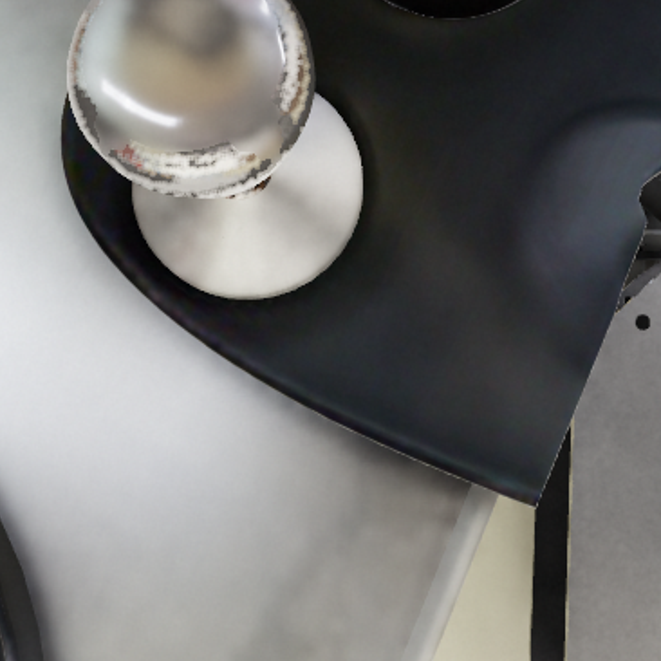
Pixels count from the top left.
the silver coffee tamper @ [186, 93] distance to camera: 14.8 centimetres
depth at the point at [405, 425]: 21.8 centimetres
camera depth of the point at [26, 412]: 23.4 centimetres
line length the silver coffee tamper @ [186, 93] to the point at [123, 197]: 9.0 centimetres
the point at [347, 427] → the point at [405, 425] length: 1.4 centimetres
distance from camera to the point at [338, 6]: 23.1 centimetres
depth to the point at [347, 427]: 22.0 centimetres
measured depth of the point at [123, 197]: 23.2 centimetres
